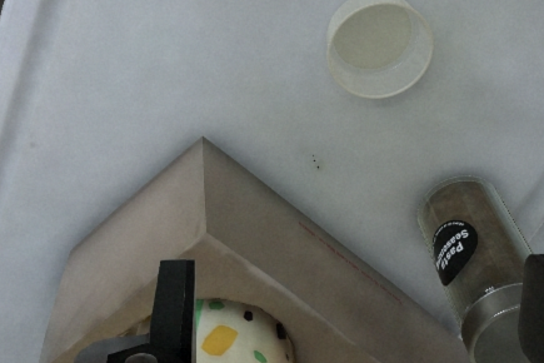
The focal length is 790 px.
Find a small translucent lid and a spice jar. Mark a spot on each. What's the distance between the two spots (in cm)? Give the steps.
Small translucent lid: pixel (387, 38), depth ≈ 35.3 cm
Spice jar: pixel (463, 214), depth ≈ 36.5 cm
Gap across the image ≈ 8.8 cm
Depth gap = 36.5 - 35.3 = 1.2 cm
Total distance = sqrt(gap across the image^2 + depth gap^2) = sqrt(8.8^2 + 1.2^2) = 8.9 cm
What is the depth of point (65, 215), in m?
0.395
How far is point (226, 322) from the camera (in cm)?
32.7
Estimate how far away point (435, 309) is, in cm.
43.9
